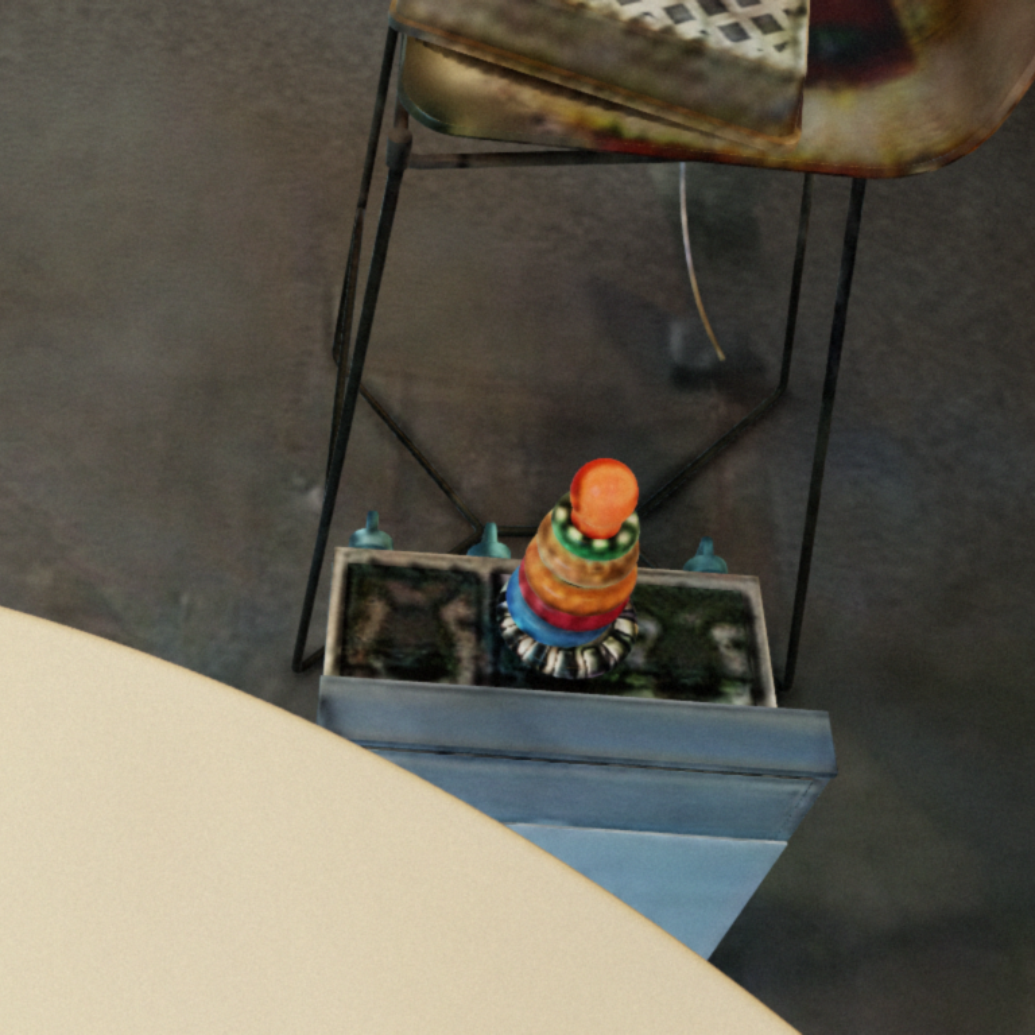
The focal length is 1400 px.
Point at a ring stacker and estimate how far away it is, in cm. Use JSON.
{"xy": [581, 586], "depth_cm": 109.3}
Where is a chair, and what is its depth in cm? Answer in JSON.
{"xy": [882, 72], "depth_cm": 105.5}
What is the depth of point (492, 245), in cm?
199.0
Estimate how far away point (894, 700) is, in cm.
156.7
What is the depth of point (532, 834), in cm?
107.5
